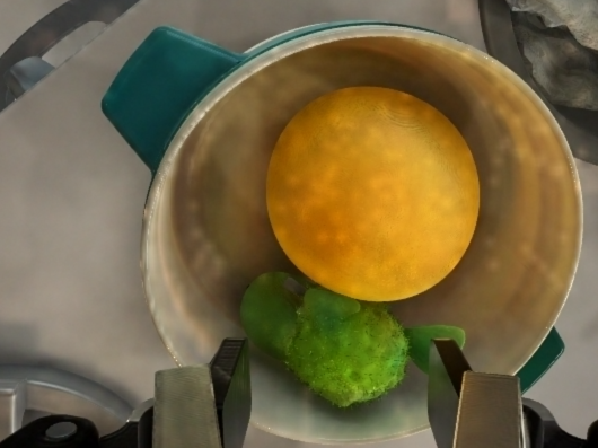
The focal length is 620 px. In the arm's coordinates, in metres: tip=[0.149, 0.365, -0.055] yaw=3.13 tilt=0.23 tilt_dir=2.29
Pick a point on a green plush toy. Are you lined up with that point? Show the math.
Green plush toy: pixel (357, 360)
Spot straight below the gripper: (324, 319)
Gap right in the image ≈ 0.008 m
Gap up in the image ≈ -0.010 m
Image right, in the arm's axes = (cos(yaw), sin(yaw)) = (cos(3.13), sin(3.13)) = (-1.000, 0.012)
Image up, in the arm's axes = (-sin(yaw), cos(yaw)) = (-0.012, -1.000)
Move = gap right * image right + gap up * image up = 0.008 * (-1.000, 0.012) + (-0.010) * (-0.012, -1.000) = (-0.008, 0.010) m
Goal = tip + move = (0.149, 0.365) + (-0.008, 0.010) = (0.141, 0.375) m
Distance to move = sqrt((-0.008)^2 + 0.010^2) = 0.013 m
Lined up (within 0.02 m)? 0.013 < 0.02, so yes
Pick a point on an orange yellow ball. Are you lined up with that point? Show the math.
Orange yellow ball: pixel (398, 199)
Spot straight below the gripper: (324, 319)
Gap right in the image ≈ 0.018 m
Gap up in the image ≈ 0.041 m
Image right, in the arm's axes = (cos(yaw), sin(yaw)) = (cos(3.13), sin(3.13)) = (-1.000, 0.012)
Image up, in the arm's axes = (-sin(yaw), cos(yaw)) = (-0.012, -1.000)
Move = gap right * image right + gap up * image up = 0.018 * (-1.000, 0.012) + 0.041 * (-0.012, -1.000) = (-0.018, -0.041) m
Goal = tip + move = (0.149, 0.365) + (-0.018, -0.041) = (0.131, 0.324) m
Distance to move = sqrt((-0.018)^2 + (-0.041)^2) = 0.045 m
Lined up (within 0.02 m)? 0.045 >= 0.02, so no
